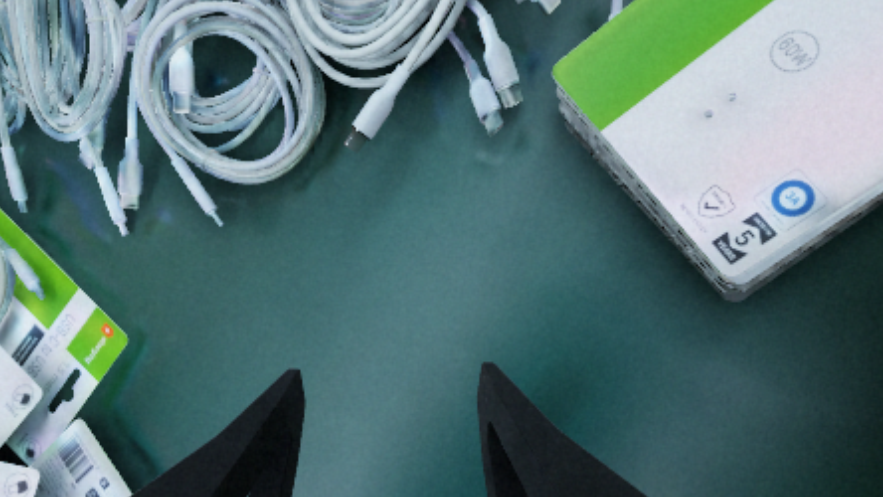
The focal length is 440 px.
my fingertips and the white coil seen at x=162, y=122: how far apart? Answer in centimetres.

approx 17.5 cm

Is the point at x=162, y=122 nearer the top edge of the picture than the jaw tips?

Yes.

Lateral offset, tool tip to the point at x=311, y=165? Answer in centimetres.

Probably 4.2 cm left.

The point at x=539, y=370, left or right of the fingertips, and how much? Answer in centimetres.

Maybe 6.2 cm right.

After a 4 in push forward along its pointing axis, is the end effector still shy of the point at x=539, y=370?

No.

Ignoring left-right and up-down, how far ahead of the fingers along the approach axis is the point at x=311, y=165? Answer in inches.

I'd say 5.1 in.

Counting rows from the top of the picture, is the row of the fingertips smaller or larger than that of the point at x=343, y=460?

The row number is smaller for the fingertips.

